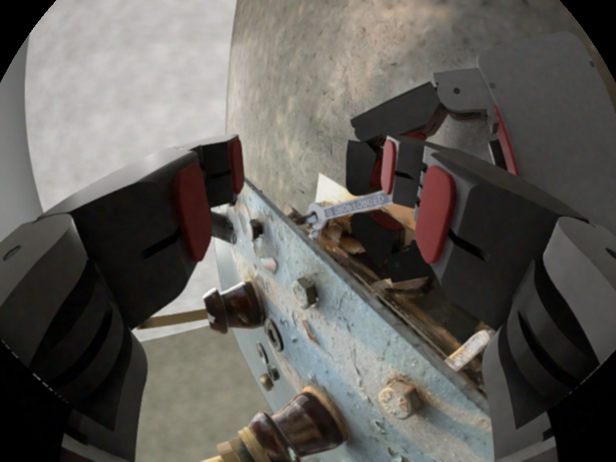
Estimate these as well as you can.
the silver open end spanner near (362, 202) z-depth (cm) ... 22
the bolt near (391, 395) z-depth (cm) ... 7
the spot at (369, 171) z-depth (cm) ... 21
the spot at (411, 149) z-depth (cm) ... 12
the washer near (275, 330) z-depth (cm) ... 18
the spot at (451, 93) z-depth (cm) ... 14
